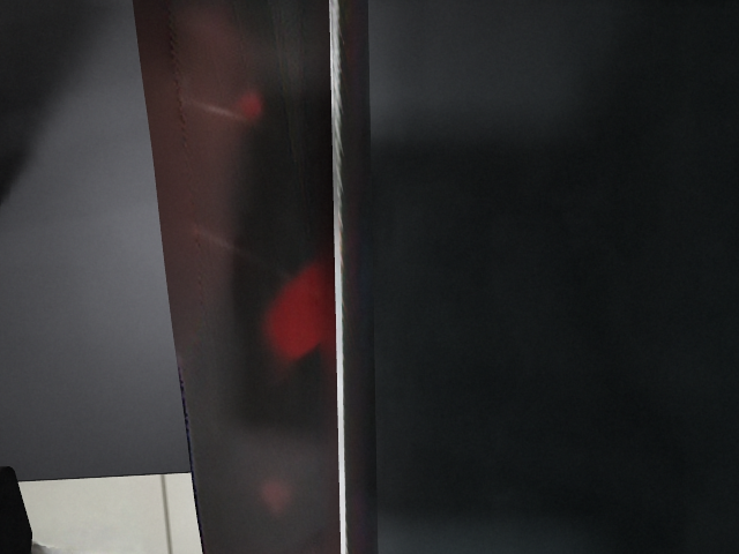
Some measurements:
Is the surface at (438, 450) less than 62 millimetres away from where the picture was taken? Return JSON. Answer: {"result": false}
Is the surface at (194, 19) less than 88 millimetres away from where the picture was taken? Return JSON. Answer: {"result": false}
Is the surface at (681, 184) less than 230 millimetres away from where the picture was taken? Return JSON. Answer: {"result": true}
